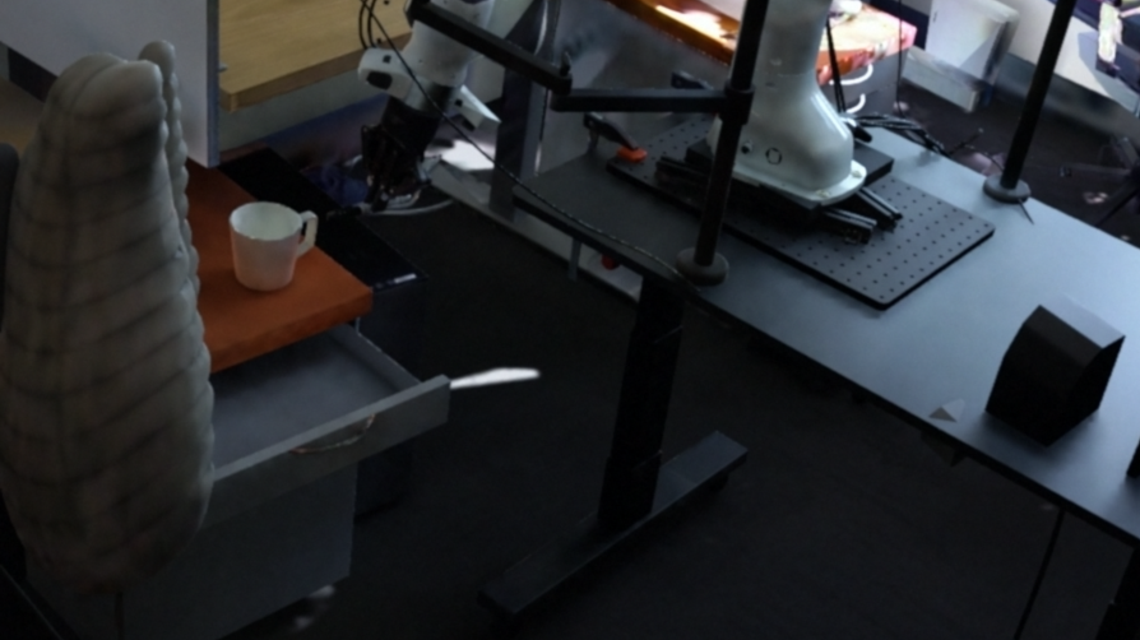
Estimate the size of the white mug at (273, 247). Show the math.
Actual span ~ 11.9 cm
Edge pixels: (273, 202), (273, 289)
Span in pixels = 289 - 202 = 87 px
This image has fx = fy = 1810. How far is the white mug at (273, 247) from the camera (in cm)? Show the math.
Distance = focal length * actual span / span in pixels = 1810 * 11.9 / 87 = 247.6 cm
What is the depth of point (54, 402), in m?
1.827
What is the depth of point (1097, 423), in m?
2.151
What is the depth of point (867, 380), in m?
2.154
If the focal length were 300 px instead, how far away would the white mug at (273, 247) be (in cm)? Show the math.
Distance = focal length * actual span / span in pixels = 300 * 11.9 / 87 = 41.0 cm
